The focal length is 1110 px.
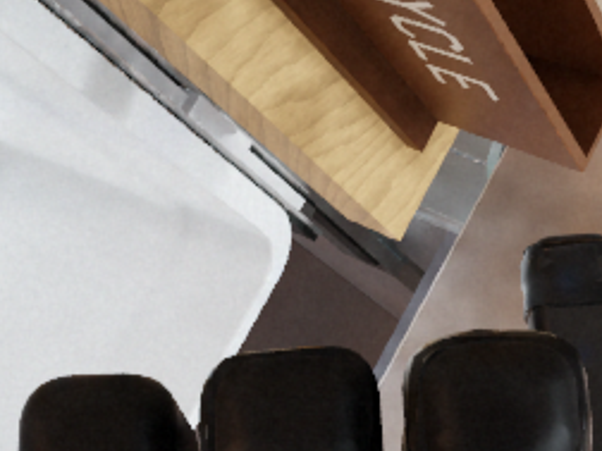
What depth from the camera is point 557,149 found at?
0.245 meters

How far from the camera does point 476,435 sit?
94 millimetres

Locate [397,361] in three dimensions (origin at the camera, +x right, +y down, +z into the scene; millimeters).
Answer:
(32, 44, 355)

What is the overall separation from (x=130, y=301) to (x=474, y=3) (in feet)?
0.833

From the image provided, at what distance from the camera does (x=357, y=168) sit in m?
0.264

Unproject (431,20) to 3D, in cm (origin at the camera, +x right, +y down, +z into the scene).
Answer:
(2.5, -3.9, 21.0)

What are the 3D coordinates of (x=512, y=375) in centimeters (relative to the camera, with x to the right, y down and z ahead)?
(1.8, 1.3, 9.5)

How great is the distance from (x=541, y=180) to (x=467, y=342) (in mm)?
265

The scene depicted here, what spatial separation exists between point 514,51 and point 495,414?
12.5 centimetres

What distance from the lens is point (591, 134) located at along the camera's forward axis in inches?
9.93

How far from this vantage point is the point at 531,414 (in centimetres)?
9.4

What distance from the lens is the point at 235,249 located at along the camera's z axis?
0.405 m

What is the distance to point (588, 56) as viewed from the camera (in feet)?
0.816

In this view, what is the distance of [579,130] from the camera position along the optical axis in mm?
254

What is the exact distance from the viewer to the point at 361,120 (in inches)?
10.18

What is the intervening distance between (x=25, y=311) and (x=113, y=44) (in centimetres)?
15.7
